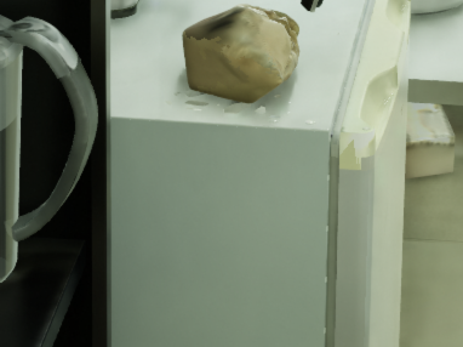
the crumpled brown paper bag seen at (258, 37) ↔ the pitcher seen at (10, 144) distance = 29 cm
the white mini fridge seen at (364, 161) depth = 249 cm
the crumpled brown paper bag seen at (258, 37) grip opening = 12 cm
